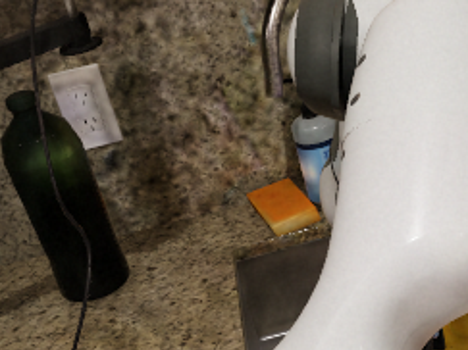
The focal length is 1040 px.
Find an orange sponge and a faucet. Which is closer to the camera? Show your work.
Orange sponge: pixel (297, 214), depth: about 144.7 cm
Faucet: pixel (274, 6), depth: about 124.6 cm
Depths: 124.6 < 144.7
Answer: faucet
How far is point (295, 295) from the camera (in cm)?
150.0
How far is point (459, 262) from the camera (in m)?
0.588
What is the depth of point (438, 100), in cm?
60.6
